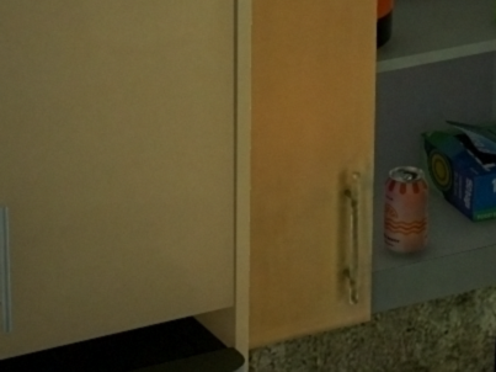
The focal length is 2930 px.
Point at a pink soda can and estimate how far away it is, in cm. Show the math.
Location: (400, 212)
Opposite edges: (406, 166), (406, 253)
Apparent size = 253 - 166 = 87 px
Physical size ≈ 13.1 cm
Distance from the camera = focal length · physical size / apparent size = 2930 · 13.1 / 87 = 441.2 cm
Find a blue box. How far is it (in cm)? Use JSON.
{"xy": [478, 186], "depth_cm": 449.6}
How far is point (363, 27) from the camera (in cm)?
416.1
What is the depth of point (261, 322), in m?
4.247
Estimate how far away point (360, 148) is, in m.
4.231
